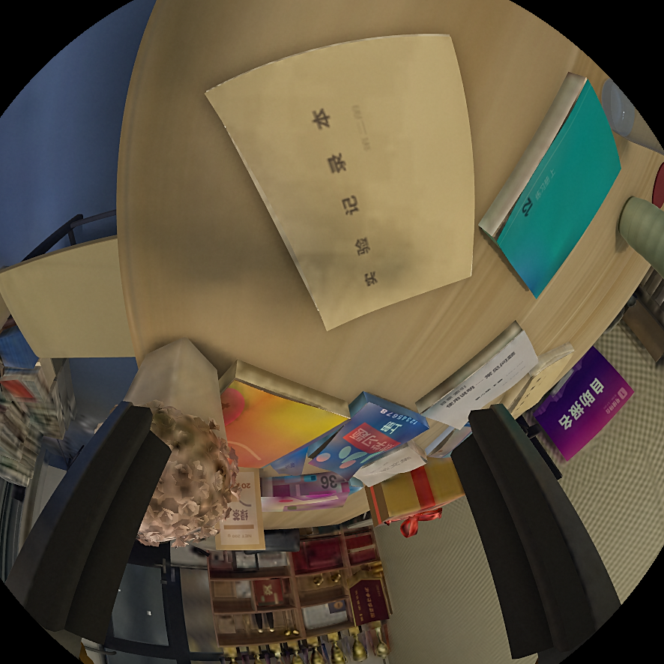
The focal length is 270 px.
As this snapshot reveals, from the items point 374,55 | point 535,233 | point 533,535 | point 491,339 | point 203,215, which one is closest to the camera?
point 533,535

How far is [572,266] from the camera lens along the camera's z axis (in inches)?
9.66

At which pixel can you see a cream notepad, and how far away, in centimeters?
(367, 141), 12.6 centimeters

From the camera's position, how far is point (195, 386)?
199mm

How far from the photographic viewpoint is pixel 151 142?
110 mm

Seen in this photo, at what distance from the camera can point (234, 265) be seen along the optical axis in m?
0.184

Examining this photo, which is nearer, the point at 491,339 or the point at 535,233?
the point at 535,233

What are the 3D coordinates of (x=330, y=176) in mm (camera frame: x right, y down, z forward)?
(0, -89, 139)

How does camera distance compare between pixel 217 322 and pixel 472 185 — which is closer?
pixel 472 185

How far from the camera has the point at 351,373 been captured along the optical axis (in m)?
0.300

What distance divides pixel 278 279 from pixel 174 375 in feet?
0.354

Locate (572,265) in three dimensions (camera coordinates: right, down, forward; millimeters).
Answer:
(304, -89, 244)

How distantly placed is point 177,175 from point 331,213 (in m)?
0.100

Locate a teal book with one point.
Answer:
(545, 216)

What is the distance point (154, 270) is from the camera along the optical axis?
16.9 cm

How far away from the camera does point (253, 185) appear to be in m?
0.148

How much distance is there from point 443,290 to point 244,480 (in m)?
0.436

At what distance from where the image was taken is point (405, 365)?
30.9cm

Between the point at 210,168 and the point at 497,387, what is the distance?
0.448 m

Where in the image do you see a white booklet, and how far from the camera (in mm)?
[515,354], 315 mm
